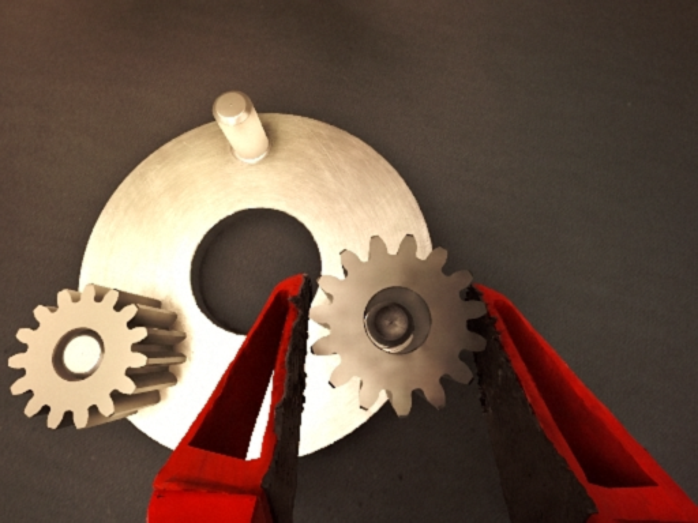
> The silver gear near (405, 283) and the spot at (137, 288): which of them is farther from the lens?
My answer is the spot at (137, 288).
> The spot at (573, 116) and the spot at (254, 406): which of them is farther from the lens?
My answer is the spot at (573, 116).
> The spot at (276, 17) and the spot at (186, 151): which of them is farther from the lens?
My answer is the spot at (276, 17).
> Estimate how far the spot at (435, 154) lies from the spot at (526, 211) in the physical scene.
Somewhere around 45 millimeters.
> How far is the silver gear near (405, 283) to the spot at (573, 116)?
Estimated: 134 millimeters.
